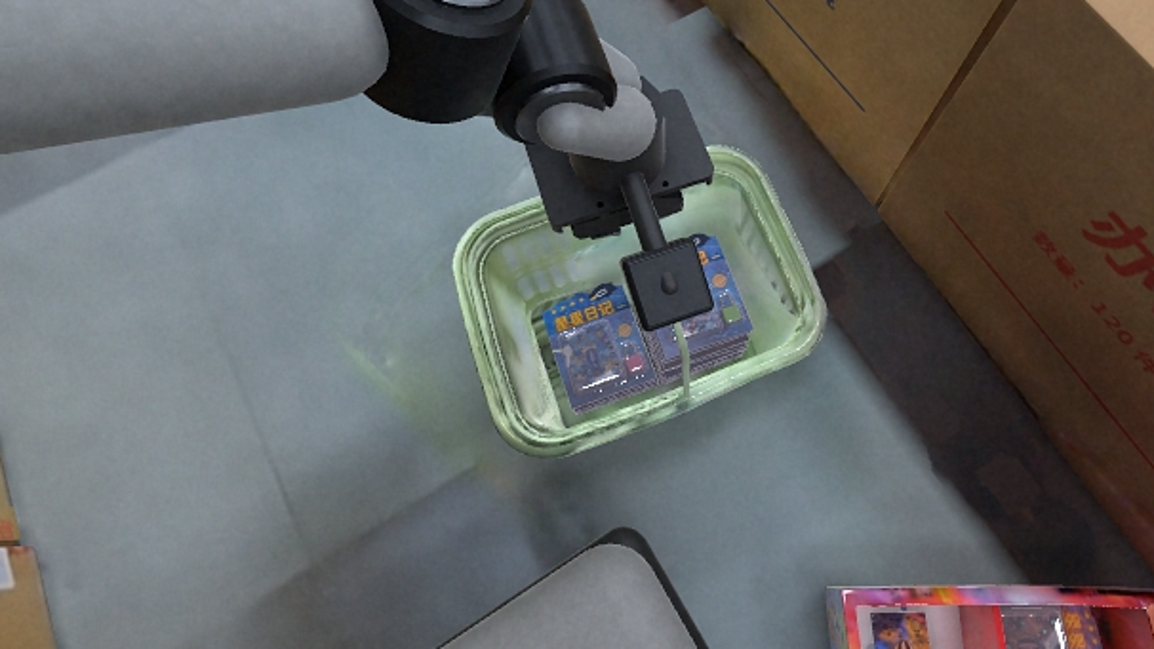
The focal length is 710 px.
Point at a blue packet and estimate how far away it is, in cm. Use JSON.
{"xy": [606, 320], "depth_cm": 79.0}
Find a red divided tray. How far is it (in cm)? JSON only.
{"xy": [979, 625], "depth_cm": 66.8}
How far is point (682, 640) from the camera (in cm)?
54.7
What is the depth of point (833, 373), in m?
0.812
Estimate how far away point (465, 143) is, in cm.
93.2
